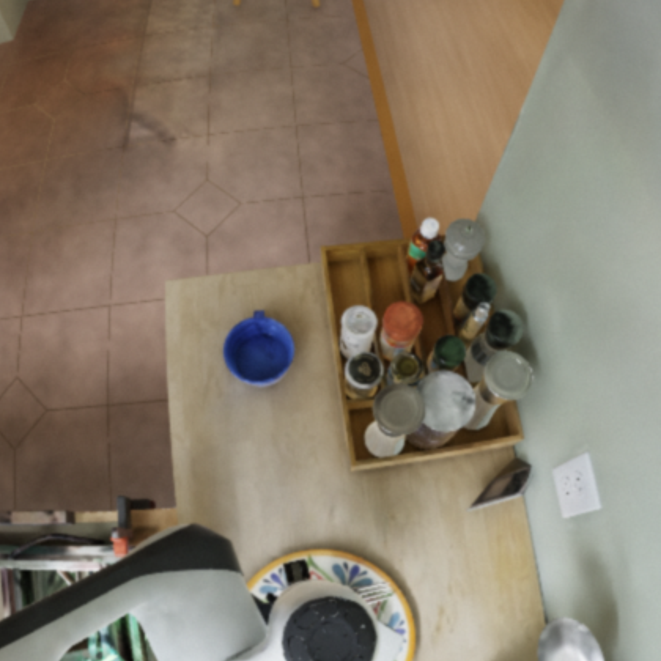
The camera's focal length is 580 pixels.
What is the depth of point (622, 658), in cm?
55.8
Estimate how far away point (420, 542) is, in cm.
82.6
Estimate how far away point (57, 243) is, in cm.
196.7
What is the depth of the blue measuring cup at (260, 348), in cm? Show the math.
Physical size ~ 11.1 cm
Edge pixels: (234, 375), (284, 325)
Size in the image = sqrt((284 - 234)**2 + (375 - 325)**2) = 71 px
Distance from the camera = focal length * physical size / size in the image = 580 * 11.1 / 71 = 90.7 cm
